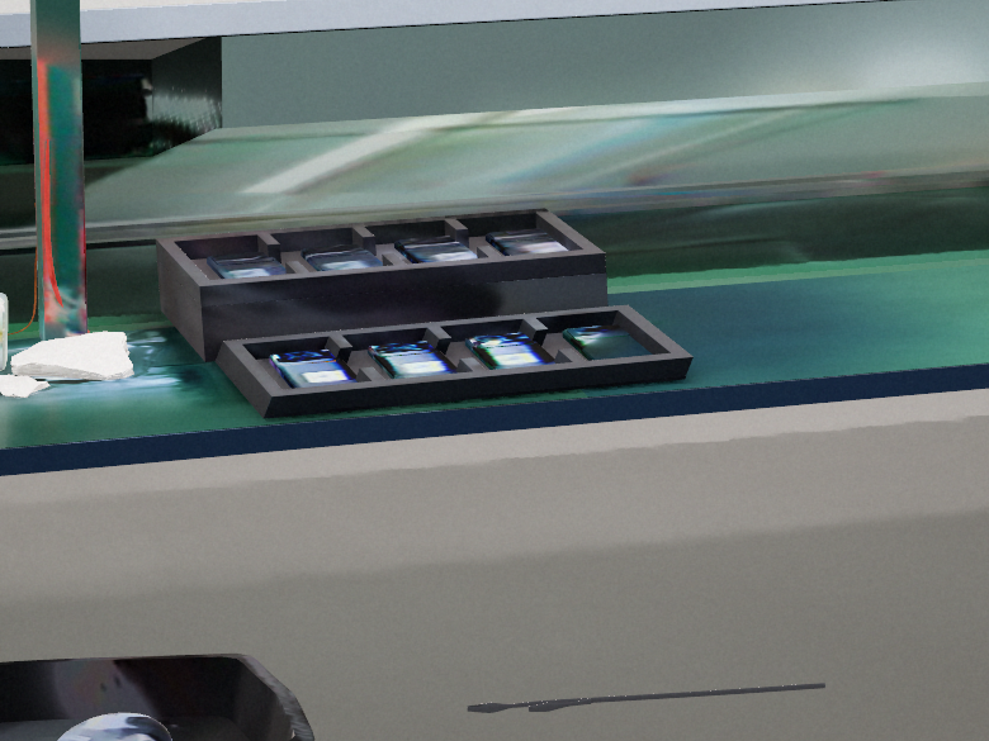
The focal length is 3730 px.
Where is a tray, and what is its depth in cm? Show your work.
Pixel: (250, 360)
Opposite edges: (230, 380), (674, 341)
Span in pixels = √((674 - 230)² + (380 - 341)²) = 446 px
Physical span ≈ 50.4 cm
Depth = focal length · physical span / span in pixels = 3730 · 50.4 / 446 = 421.5 cm
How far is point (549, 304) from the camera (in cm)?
435.3
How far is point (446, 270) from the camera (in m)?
4.298
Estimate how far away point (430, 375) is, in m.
4.146
